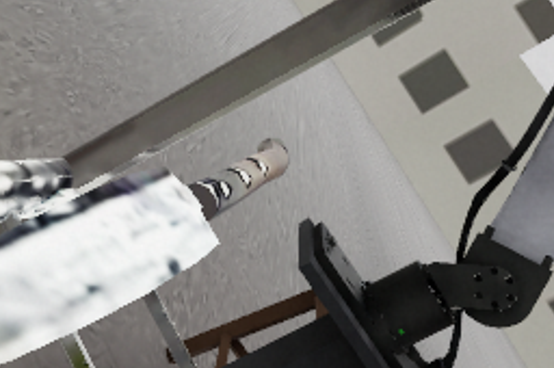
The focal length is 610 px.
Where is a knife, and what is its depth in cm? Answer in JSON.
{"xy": [59, 280], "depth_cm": 19.3}
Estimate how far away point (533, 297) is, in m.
0.491
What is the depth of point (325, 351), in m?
0.552
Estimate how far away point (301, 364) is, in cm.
55.9
